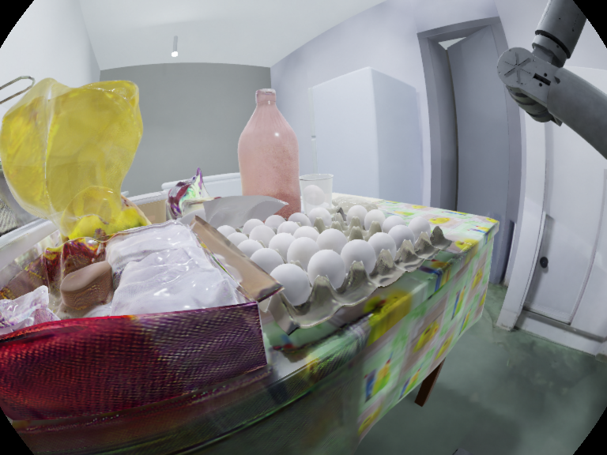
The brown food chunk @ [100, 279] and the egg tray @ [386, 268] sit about 335 mm from each other.
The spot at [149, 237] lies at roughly 279 mm from the camera.
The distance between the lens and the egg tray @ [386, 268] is 269 mm.
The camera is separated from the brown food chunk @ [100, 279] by 205 mm.
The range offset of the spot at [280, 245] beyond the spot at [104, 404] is 218 mm.
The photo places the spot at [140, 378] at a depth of 110 mm.
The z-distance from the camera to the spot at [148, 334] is 107 mm.
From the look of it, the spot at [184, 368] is 127 mm from the camera.
